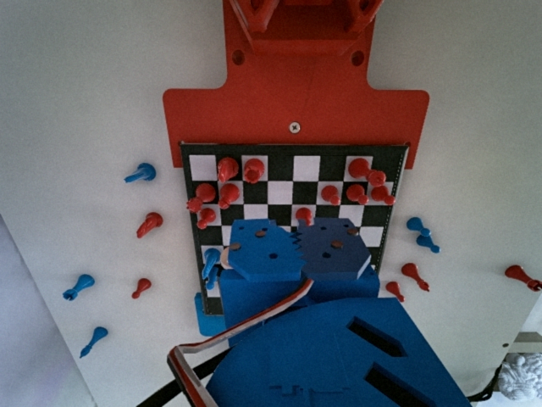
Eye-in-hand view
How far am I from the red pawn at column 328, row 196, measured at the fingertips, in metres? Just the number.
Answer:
0.054
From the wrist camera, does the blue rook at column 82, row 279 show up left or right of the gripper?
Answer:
left
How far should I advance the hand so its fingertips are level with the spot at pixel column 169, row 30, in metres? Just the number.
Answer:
0.057
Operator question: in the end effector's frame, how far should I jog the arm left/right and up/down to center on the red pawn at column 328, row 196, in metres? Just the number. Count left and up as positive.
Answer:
(-0.044, +0.012)
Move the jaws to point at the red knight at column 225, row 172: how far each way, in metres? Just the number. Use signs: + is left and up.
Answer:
(+0.036, +0.035)
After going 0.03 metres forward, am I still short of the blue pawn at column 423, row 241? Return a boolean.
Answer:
true
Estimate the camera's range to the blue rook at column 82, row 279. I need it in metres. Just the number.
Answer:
0.239
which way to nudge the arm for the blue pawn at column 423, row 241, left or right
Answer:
right
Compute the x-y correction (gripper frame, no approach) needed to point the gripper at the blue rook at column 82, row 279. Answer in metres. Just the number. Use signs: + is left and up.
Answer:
(+0.212, -0.094)
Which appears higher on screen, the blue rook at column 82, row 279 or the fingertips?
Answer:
the fingertips
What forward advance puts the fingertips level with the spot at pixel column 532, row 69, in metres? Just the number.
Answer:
0.055
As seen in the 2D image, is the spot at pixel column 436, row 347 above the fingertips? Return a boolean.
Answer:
false
